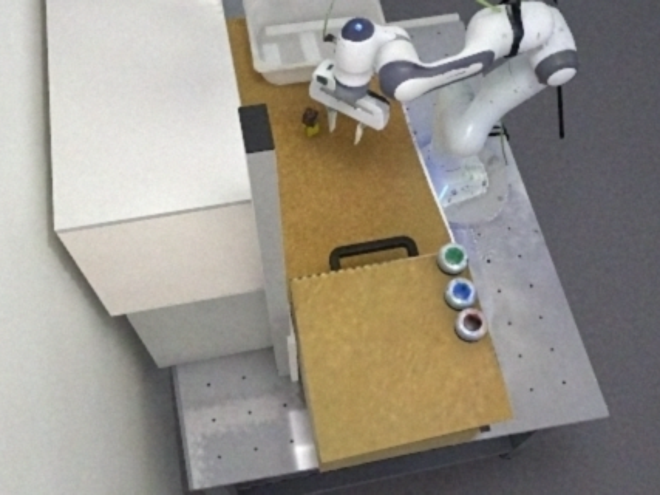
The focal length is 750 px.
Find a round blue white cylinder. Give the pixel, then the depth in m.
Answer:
[458, 302], 1.656 m

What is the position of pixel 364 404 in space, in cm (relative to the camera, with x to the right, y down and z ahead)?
(7.3, 33.4, 159.0)

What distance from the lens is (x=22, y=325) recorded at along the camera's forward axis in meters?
1.13

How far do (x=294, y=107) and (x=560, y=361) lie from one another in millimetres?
1047

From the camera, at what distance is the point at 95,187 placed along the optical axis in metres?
1.33

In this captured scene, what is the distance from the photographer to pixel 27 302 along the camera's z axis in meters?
1.17

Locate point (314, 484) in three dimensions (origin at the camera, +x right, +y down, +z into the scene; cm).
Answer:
(-5.1, 79.0, 248.7)

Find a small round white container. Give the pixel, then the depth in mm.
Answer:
[464,333], 1625 mm

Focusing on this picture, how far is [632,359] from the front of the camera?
2.92m

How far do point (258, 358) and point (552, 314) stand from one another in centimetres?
84.4

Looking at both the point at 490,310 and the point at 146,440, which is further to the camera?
the point at 490,310

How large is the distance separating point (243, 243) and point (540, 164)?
2.18 m

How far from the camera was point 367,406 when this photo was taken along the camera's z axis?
5.214 feet

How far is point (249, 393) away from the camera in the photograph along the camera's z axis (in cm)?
201.2

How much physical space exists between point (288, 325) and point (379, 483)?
4.065ft

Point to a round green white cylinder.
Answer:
(459, 268)

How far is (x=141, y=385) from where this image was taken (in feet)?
6.68

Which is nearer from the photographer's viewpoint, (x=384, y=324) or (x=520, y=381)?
(x=384, y=324)

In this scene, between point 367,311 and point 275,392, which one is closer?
point 367,311

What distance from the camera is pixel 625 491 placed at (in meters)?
2.69

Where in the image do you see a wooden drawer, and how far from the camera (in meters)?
(411, 248), 1.815 meters
